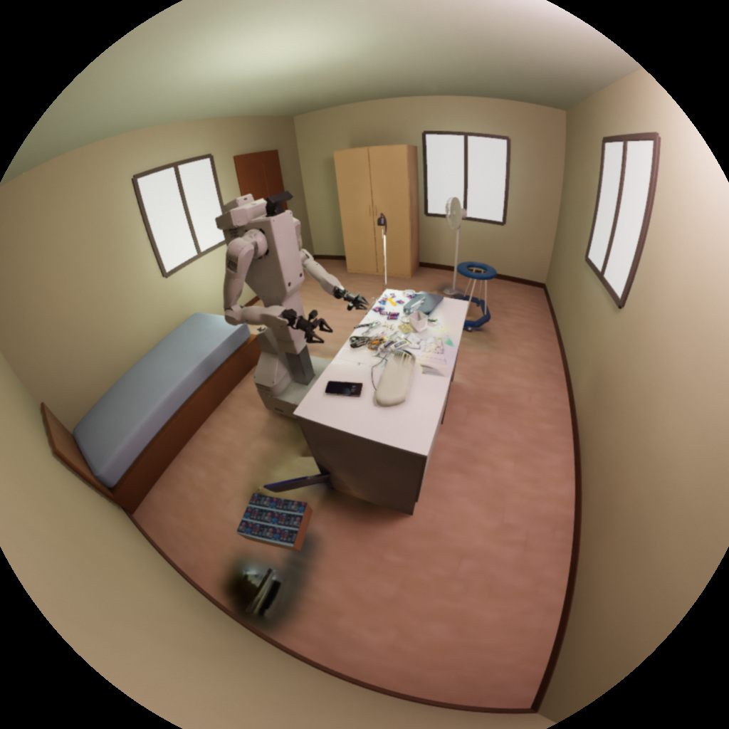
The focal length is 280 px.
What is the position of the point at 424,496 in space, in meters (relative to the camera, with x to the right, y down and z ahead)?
(0.366, 0.804, 1.555)

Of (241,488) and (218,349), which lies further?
(218,349)

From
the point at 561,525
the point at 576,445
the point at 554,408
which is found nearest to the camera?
the point at 561,525

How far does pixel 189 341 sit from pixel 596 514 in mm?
3331

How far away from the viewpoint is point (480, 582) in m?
1.102

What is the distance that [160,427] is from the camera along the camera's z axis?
5.569 ft

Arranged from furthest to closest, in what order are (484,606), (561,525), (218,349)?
(218,349) > (561,525) > (484,606)

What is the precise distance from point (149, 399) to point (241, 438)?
2.690ft

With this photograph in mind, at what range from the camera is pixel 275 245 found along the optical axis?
1278 mm

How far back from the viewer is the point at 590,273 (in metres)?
1.764

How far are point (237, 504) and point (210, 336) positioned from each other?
148.0 centimetres

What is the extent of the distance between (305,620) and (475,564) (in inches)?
38.22

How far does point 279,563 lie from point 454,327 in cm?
171.5

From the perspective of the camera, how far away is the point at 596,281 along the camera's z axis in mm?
1647

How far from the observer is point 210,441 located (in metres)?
1.966

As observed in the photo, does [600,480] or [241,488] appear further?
[241,488]

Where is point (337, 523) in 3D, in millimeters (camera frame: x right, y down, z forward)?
(-157, 937, 1468)

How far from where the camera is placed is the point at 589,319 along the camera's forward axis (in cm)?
176.6

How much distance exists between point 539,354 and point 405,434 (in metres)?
2.108

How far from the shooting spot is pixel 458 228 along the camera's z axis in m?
2.798

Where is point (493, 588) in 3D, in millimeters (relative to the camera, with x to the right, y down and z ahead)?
(696, 1206, 1059)

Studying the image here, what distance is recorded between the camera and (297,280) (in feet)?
4.960
